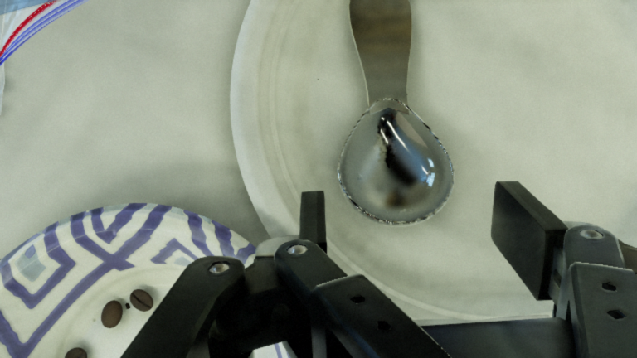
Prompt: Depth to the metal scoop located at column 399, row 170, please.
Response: The metal scoop located at column 399, row 170 sits about 8.8 inches away.

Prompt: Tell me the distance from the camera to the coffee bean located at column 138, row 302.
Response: 8.5 inches.

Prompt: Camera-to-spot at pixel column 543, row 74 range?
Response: 9.2 inches from the camera.

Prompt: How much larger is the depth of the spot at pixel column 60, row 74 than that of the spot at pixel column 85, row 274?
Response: About 1.3 inches further away.

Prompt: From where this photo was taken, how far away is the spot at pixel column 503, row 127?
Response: It's roughly 9.1 inches from the lens.

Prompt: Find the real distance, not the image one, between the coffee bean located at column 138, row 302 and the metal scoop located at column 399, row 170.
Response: Approximately 5.0 inches.

